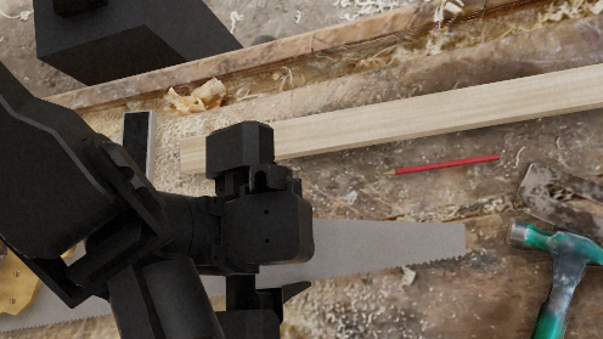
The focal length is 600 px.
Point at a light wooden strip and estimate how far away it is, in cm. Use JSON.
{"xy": [311, 139], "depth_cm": 57.0}
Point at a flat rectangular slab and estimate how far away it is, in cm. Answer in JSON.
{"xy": [601, 205], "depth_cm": 50.2}
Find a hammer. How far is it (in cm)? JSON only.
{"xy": [563, 283], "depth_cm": 48.8}
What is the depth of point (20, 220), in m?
0.326
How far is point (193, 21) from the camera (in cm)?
85.0
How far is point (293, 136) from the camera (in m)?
0.576
